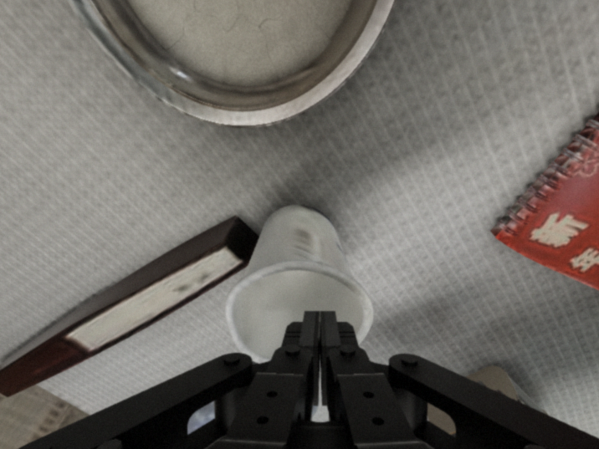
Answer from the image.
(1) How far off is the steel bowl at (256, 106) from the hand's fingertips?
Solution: 10.9 centimetres
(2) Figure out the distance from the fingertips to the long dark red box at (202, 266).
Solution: 10.6 centimetres
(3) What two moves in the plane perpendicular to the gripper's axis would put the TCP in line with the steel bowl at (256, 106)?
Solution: left 3.0 centimetres; up 10.2 centimetres
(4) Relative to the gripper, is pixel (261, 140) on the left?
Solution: yes
